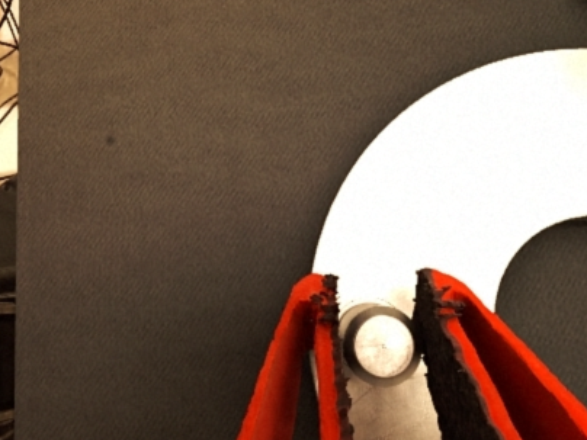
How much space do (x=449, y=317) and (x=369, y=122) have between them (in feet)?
0.22

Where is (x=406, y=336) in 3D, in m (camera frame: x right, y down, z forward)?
(0.020, 0.021, 0.084)

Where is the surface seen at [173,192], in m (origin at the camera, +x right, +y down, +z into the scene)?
(-0.033, -0.008, 0.126)

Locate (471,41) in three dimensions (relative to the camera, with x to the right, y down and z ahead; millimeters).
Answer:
(50, -50, 128)

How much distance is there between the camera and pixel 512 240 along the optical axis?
4.36 inches

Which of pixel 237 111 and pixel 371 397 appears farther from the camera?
pixel 237 111

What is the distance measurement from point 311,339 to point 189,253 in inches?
1.88

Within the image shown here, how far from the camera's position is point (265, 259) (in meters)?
0.12

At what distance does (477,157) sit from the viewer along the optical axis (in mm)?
114

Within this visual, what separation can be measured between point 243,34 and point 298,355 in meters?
0.09

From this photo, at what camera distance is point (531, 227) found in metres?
0.11

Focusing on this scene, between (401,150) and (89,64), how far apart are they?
0.307ft

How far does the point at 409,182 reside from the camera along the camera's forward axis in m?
0.11

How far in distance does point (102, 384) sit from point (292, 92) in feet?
0.30

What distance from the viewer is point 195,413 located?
0.12 meters

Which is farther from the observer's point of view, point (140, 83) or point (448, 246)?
point (140, 83)

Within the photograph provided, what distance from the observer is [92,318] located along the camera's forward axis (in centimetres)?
12.2

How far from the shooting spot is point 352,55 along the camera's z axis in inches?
5.09

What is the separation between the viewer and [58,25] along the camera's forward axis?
137mm

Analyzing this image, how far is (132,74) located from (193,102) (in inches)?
0.81
